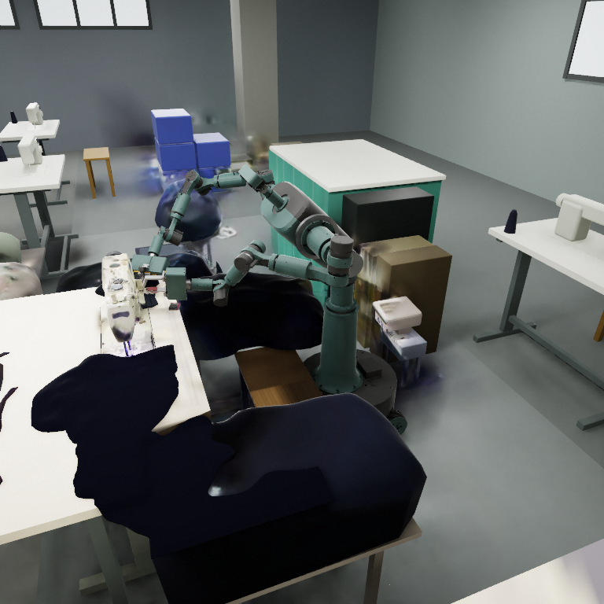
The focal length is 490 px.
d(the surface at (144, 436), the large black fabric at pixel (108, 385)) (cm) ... 28
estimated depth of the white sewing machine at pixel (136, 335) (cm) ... 183
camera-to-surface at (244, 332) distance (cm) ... 222
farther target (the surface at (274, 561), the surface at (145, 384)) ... surface at (145, 384)
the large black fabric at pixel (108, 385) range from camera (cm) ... 156
